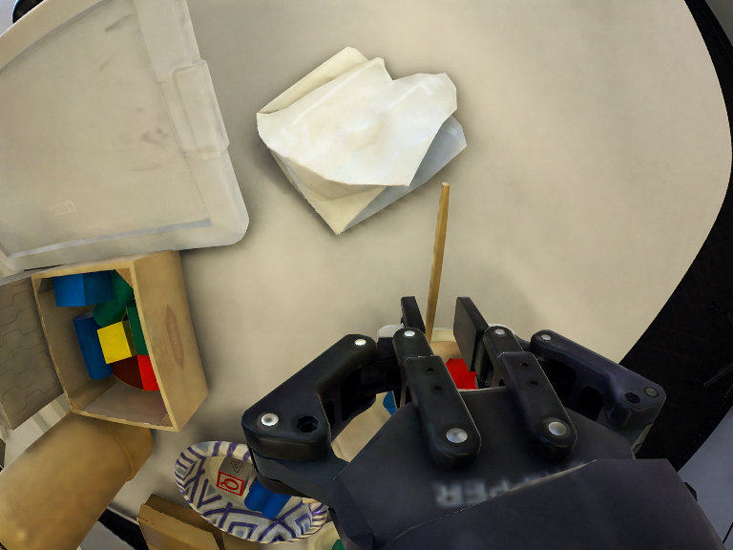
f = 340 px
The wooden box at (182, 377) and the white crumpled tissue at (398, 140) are 23.0 cm apart.
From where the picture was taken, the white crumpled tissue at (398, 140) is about 19.0 cm away.
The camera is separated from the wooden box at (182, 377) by 22.8 cm.
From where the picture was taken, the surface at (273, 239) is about 24.1 cm away.
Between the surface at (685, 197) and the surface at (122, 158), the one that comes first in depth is the surface at (122, 158).
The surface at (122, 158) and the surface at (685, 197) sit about 49.0 cm from each other.
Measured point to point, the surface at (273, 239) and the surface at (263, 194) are 3.4 cm apart.
